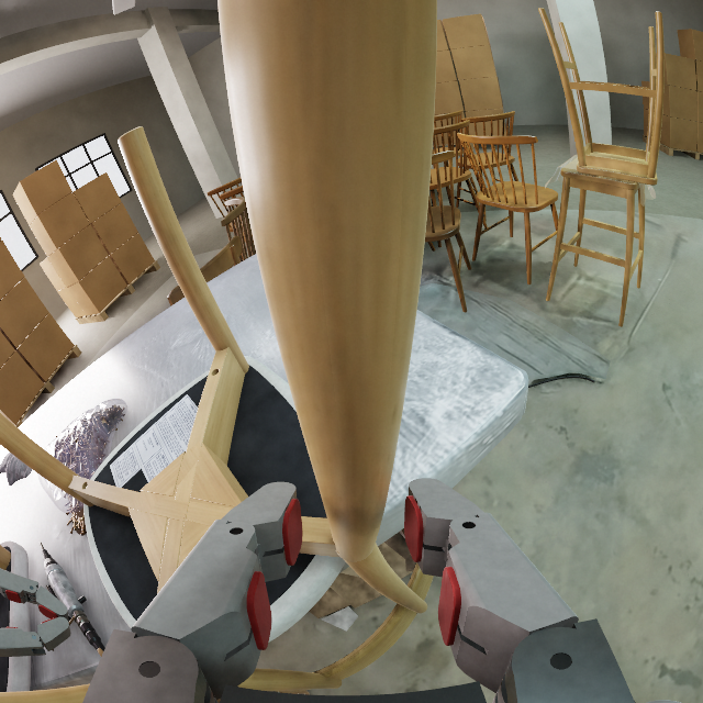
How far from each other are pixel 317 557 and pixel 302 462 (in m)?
0.12

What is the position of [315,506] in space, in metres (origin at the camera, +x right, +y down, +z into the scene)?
(-0.040, 0.174, 0.359)

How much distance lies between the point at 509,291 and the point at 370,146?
1962mm

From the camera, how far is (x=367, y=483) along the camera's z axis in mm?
133

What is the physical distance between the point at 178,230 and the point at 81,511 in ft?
1.88

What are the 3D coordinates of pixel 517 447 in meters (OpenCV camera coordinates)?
(0.606, 0.350, 1.127)

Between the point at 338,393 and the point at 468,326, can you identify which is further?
the point at 468,326

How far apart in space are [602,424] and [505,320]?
0.73 m

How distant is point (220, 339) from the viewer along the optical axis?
0.51 meters

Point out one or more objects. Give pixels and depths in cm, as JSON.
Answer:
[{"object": "light wood chair", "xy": [370, 136], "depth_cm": 4.4}]

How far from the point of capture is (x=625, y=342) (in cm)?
126.9

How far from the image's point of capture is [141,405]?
0.69 meters

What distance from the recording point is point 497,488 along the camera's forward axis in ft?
3.43

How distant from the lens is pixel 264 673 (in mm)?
292

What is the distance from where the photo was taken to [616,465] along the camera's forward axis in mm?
923

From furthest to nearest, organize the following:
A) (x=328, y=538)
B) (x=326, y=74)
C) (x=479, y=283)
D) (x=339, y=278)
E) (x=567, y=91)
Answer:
(x=479, y=283)
(x=567, y=91)
(x=328, y=538)
(x=339, y=278)
(x=326, y=74)

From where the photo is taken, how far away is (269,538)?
0.450ft

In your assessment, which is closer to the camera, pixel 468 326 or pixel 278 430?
pixel 278 430
